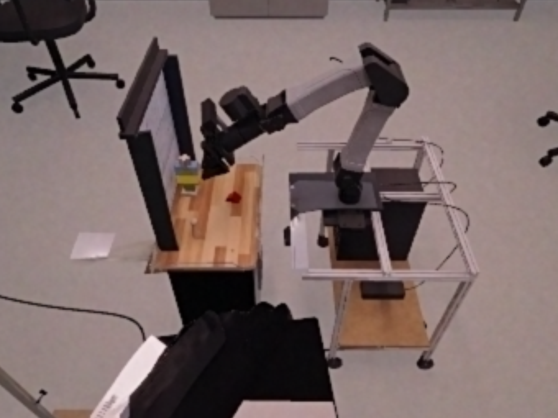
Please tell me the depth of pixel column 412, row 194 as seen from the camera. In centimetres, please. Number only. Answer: 125.9
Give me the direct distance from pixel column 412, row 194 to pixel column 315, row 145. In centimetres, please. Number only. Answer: 35.1
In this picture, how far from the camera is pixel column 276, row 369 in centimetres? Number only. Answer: 93.0
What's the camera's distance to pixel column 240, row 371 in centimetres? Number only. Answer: 89.9
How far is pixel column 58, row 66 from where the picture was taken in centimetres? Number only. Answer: 249.9
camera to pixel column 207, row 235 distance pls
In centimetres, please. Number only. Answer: 113.1
